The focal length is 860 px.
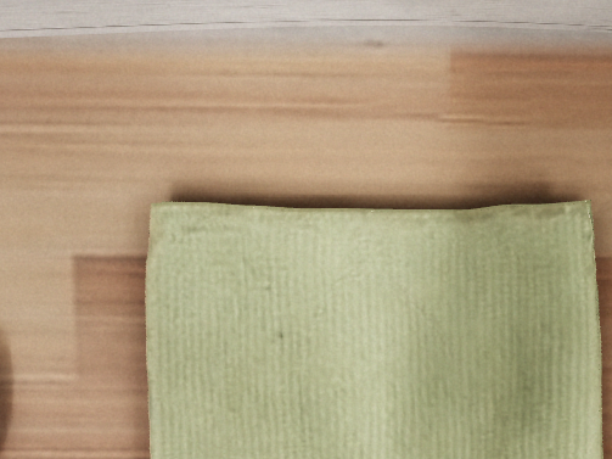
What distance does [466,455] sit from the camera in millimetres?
201

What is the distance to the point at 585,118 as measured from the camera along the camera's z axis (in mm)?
197

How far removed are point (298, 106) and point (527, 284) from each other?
6.8 cm

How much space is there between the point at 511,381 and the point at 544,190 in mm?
46

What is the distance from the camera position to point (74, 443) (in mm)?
222

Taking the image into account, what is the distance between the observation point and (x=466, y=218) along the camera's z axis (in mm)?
195

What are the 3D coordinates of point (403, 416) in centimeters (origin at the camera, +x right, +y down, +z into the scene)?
(2.3, 4.4, 20.3)

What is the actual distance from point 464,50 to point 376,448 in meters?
0.096

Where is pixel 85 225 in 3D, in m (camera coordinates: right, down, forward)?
(-0.052, -0.001, 0.215)

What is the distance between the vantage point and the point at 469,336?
0.650 feet

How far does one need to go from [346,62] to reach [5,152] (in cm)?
8.4

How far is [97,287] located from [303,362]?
5.3cm

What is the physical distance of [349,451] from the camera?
0.674 ft

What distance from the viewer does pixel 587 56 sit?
0.196 metres

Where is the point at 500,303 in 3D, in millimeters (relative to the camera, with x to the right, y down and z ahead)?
(45, 17, 195)

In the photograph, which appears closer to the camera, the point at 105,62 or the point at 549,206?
the point at 549,206

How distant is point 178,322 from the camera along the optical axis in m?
0.206

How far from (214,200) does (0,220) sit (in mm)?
51

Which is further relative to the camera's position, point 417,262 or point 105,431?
point 105,431

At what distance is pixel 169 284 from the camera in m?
0.205

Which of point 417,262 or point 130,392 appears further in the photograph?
point 130,392
